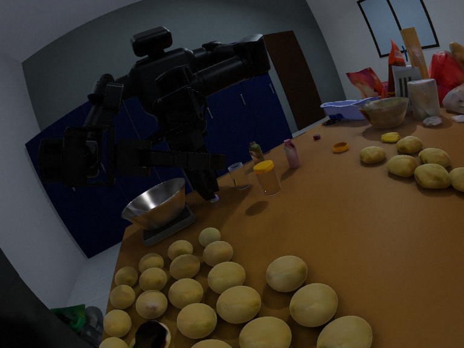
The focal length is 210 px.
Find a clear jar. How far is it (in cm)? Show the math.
Pixel: (238, 175)
Edges: (233, 163), (244, 188)
Span in pixels = sqrt((244 - 233)**2 + (188 - 163)**2) = 27 px
Real span ~ 7.3 cm
Depth = focal length * real span / span in pixels = 210 * 7.3 / 27 = 56.8 cm
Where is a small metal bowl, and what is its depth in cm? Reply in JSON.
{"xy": [147, 204], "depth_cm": 57.7}
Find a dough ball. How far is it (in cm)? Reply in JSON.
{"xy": [121, 321], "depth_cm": 21.6}
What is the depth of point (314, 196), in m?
0.377
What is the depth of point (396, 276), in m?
0.157
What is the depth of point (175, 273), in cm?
29.3
